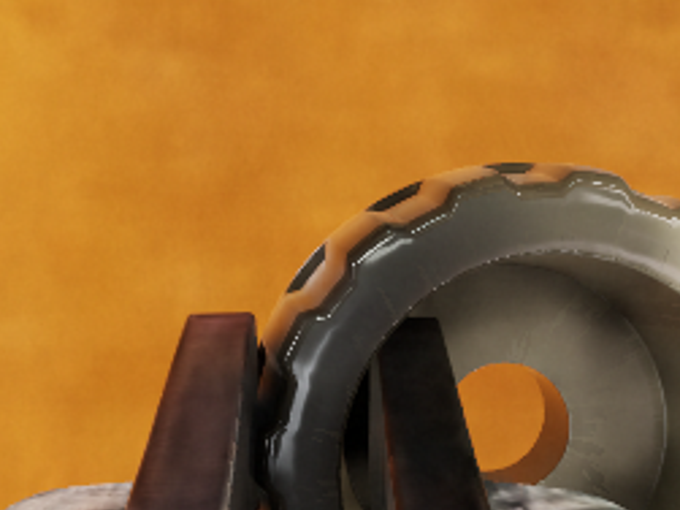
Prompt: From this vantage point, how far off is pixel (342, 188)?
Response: roughly 20.1 centimeters

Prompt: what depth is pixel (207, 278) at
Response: roughly 20.0 centimeters

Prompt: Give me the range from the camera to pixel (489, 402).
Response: roughly 19.7 centimeters

